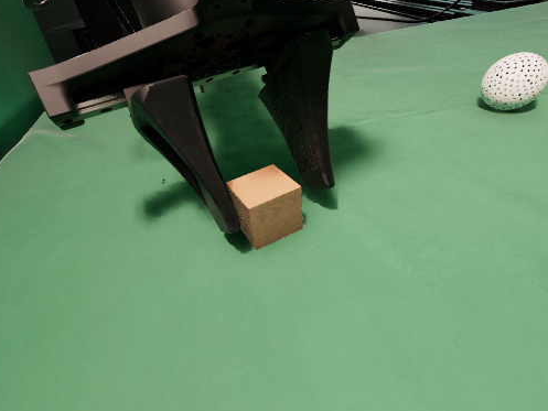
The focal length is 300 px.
Let me know the depth of the white perforated ball near (523,63). Give it in centimetres. Just the number.
Answer:
23.8
Tell me the distance from the camera to the spot at pixel (99,199). Give it in centimetres. Just the number.
Answer:
22.1
How far is the spot at pixel (75,110) from me, looking through this camera? Give it in centimetres. Just the number.
Answer:
12.1
depth of the cube block near (280,203)
Give it in centimetres. Just the number.
Answer:
15.4
